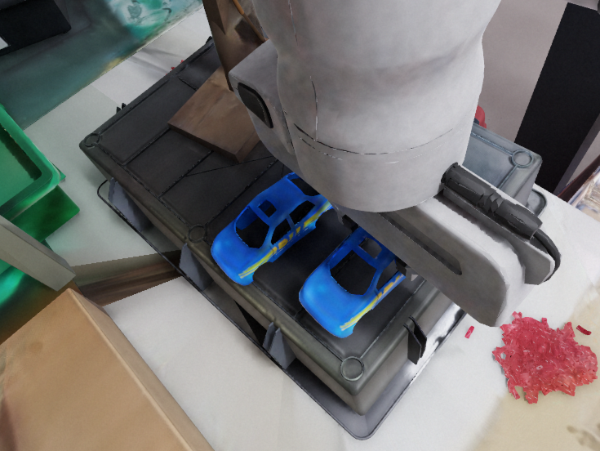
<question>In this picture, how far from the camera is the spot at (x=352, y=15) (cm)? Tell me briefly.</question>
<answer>Approximately 12.5 cm.</answer>
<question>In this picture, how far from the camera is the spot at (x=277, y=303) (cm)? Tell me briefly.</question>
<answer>Approximately 38.6 cm.</answer>
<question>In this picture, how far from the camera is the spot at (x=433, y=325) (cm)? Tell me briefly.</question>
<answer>Approximately 43.8 cm.</answer>
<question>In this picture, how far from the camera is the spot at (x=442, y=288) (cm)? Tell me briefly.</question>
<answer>Approximately 25.8 cm.</answer>
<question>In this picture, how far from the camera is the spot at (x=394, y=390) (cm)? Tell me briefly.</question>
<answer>Approximately 42.2 cm.</answer>
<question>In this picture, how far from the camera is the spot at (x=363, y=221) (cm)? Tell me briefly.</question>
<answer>Approximately 28.2 cm.</answer>
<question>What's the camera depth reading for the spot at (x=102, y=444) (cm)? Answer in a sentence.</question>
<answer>The spot at (x=102, y=444) sits about 38.6 cm away.</answer>
